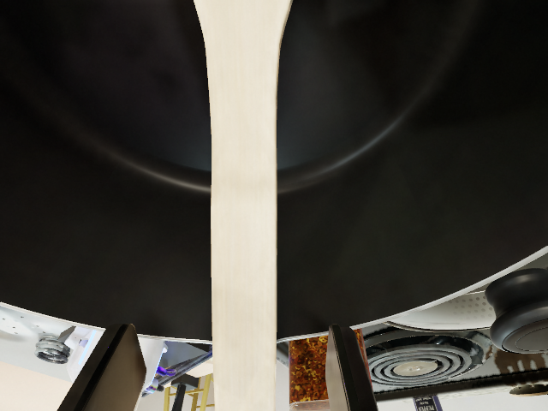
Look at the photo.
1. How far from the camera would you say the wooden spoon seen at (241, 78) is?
87 millimetres
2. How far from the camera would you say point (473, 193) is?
105 millimetres
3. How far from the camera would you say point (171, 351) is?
705 millimetres
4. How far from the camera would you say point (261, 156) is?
93 millimetres
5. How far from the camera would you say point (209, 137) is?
161 millimetres
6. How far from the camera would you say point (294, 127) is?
157 millimetres
